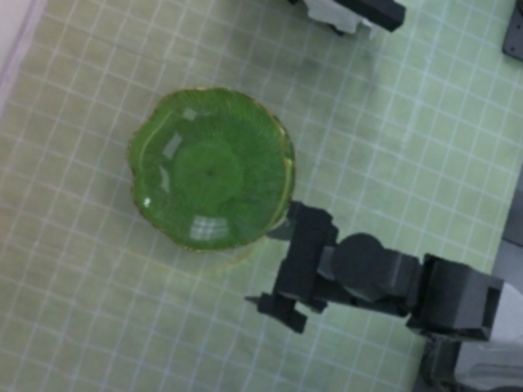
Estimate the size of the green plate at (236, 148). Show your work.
Real span ≈ 22.4 cm
Edge pixels: (148, 118), (277, 221)
Apparent span = sqrt((277 - 148)^2 + (221 - 118)^2) = 165 px
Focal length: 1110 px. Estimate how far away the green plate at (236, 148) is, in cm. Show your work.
Depth = focal length * real span / apparent span = 1110 * 22.4 / 165 = 150.7 cm
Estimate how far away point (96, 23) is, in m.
1.55
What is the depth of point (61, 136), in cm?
149.9
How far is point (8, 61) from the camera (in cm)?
149.6
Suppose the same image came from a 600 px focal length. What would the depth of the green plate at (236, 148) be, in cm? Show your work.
Depth = focal length * real span / apparent span = 600 * 22.4 / 165 = 81.5 cm
